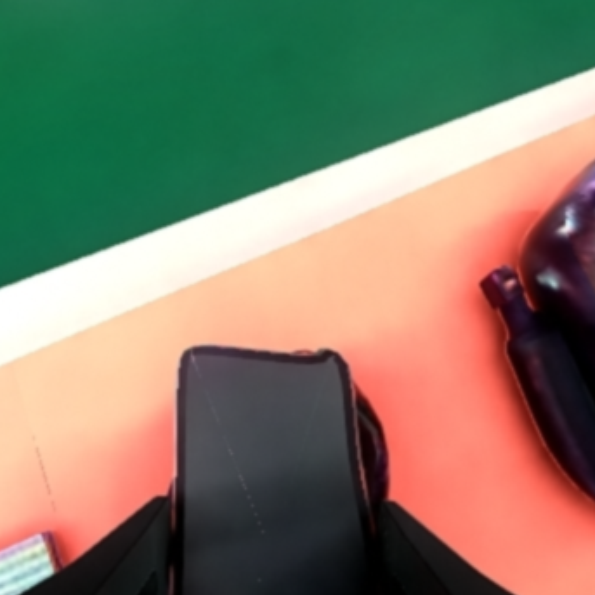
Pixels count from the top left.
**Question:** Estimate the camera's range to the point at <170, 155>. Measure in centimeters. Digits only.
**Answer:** 22.5

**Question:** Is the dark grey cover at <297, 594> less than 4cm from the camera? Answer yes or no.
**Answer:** no

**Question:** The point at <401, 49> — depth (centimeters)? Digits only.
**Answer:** 24.4

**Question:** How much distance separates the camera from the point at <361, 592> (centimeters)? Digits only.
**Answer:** 9.7

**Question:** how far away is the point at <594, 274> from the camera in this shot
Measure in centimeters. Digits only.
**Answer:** 15.5

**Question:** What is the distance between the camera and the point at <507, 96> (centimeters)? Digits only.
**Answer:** 23.8

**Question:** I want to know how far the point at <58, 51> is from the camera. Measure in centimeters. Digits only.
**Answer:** 23.9

